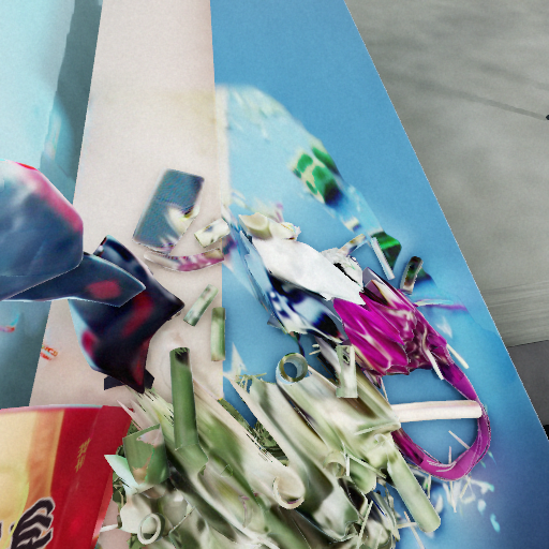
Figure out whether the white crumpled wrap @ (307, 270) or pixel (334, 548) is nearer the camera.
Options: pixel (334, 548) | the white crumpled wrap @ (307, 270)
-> pixel (334, 548)
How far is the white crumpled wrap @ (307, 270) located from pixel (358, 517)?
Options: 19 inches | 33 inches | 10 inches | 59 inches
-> 10 inches
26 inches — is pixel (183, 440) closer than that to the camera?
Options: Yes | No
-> Yes
